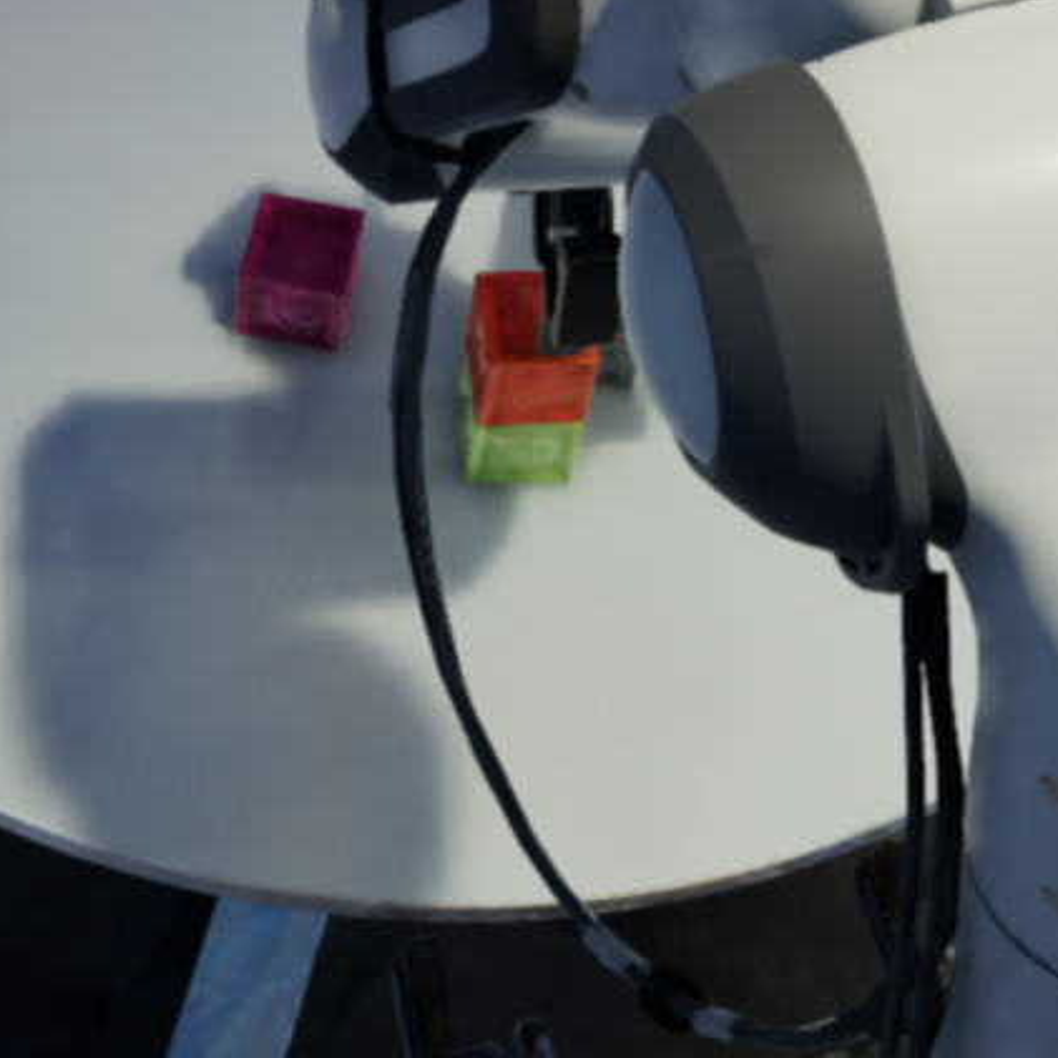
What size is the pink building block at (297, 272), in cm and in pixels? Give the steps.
True size ≈ 7.4 cm
Endpoints: (285, 343), (311, 201)
Size in pixels = √((311 - 285)² + (343 - 201)²) = 144 px
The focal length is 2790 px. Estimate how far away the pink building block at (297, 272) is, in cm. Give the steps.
Depth = focal length · true size / size in pixels = 2790 · 7.4 / 144 = 143.4 cm
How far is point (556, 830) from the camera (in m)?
1.30
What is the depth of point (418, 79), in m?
0.90
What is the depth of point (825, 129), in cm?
59.8
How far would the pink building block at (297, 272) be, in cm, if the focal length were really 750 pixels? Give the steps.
Depth = focal length · true size / size in pixels = 750 · 7.4 / 144 = 38.5 cm
